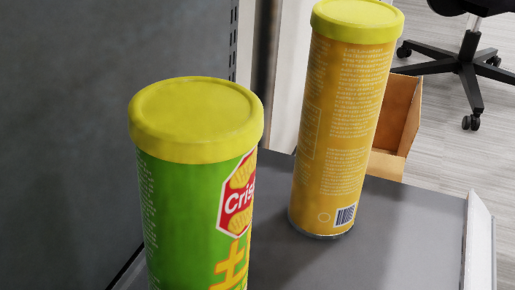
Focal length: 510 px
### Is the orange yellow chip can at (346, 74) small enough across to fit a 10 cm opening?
yes

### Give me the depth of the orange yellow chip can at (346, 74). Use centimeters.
39.4 cm

